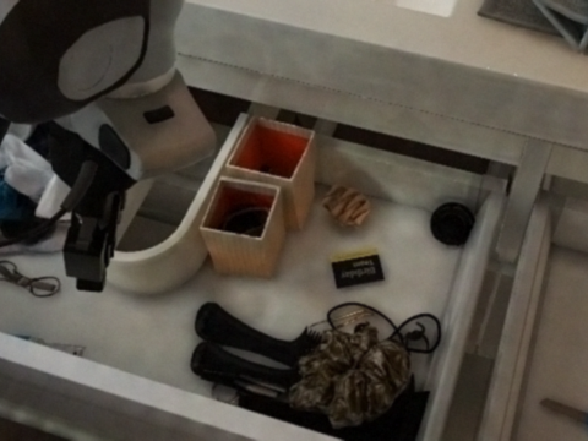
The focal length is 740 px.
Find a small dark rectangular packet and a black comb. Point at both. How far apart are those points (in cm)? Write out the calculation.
Small dark rectangular packet: at (349, 267), depth ≈ 79.2 cm
Black comb: at (233, 336), depth ≈ 74.3 cm
Gap across the image ≈ 13.2 cm
Depth gap = 79.2 − 74.3 = 4.9 cm
Distance = √(gap across the image² + depth gap²) = √(13.2² + 4.9²) = 14.1 cm
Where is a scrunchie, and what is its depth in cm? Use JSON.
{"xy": [360, 403], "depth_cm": 65.6}
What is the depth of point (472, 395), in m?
1.381
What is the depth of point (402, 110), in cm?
72.3
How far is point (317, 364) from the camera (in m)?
0.686
